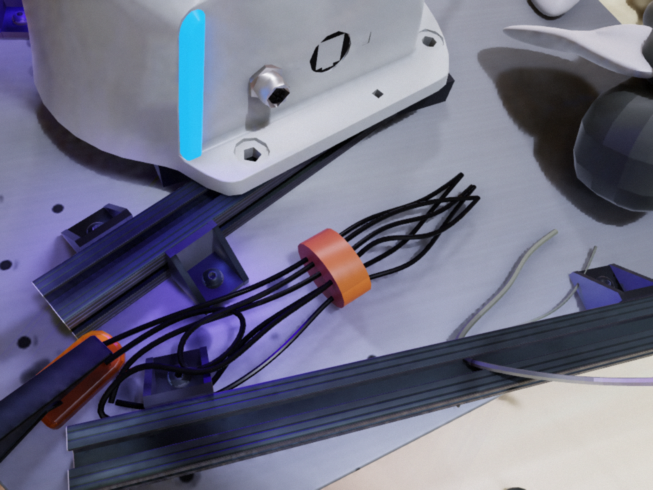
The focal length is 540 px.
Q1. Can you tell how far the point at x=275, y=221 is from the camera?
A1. Approx. 28.0cm.

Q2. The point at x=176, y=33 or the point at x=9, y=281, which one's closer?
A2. The point at x=176, y=33.

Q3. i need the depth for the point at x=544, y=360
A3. Approx. 23.6cm.

